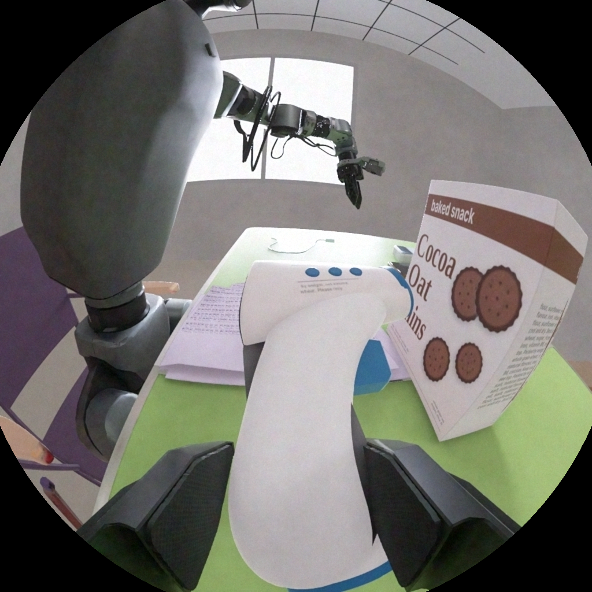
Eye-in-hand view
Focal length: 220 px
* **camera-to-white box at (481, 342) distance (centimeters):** 10.3
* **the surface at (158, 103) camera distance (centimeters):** 9.4
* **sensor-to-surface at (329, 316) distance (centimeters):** 8.6
